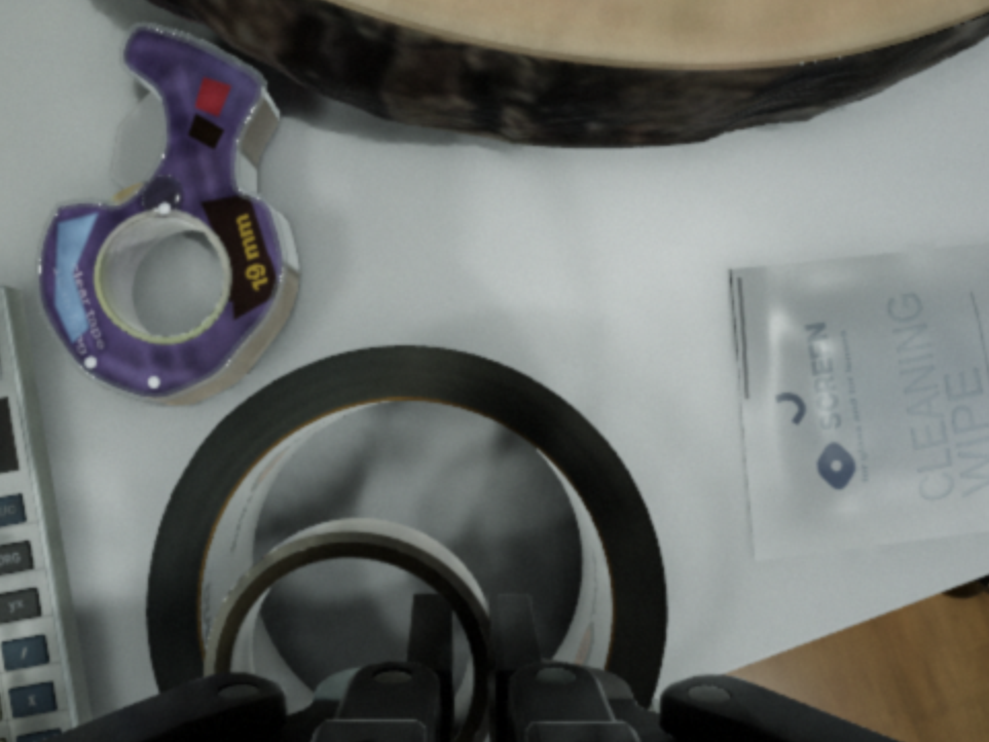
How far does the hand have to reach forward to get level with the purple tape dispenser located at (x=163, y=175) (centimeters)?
5.2 centimeters
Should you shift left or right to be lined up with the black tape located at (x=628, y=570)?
Right
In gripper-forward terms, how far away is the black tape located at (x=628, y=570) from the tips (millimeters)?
19 millimeters
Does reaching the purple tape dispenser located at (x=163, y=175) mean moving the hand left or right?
Left
